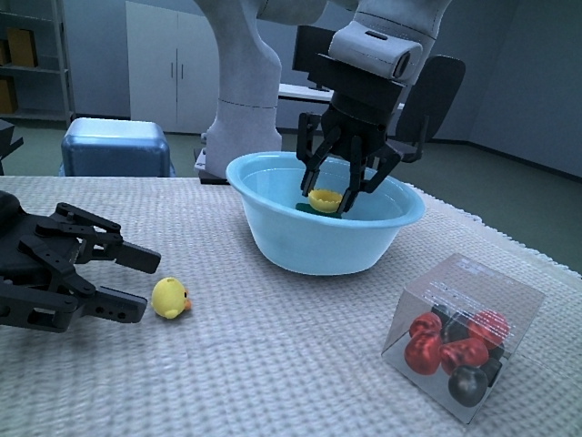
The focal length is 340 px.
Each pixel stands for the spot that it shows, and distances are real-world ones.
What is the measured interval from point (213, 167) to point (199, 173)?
0.030 metres

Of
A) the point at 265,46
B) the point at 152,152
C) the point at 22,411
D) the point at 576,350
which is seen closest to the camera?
the point at 22,411

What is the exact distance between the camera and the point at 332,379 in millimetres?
283

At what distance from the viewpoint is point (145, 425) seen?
0.227 m

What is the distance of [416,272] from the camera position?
461mm

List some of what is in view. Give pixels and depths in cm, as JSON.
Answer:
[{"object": "clear plastic box", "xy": [452, 350], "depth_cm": 25.5}, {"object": "small yellow cup", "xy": [321, 197], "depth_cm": 48.1}, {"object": "yellow toy duck", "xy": [168, 305], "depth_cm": 30.3}]

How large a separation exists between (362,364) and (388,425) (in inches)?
2.18

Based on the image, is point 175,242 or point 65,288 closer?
point 65,288

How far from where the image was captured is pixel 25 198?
1.585 ft

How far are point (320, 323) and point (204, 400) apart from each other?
13.4 centimetres

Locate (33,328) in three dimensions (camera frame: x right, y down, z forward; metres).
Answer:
(-0.176, 0.075, 0.234)

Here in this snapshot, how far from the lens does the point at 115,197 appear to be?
52.8 centimetres

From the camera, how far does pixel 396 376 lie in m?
0.296

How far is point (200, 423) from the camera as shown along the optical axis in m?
0.234

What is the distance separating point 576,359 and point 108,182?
670mm

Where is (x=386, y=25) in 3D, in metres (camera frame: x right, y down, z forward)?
(0.090, -0.183, 0.324)

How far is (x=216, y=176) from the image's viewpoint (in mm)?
647

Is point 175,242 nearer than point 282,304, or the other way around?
point 282,304
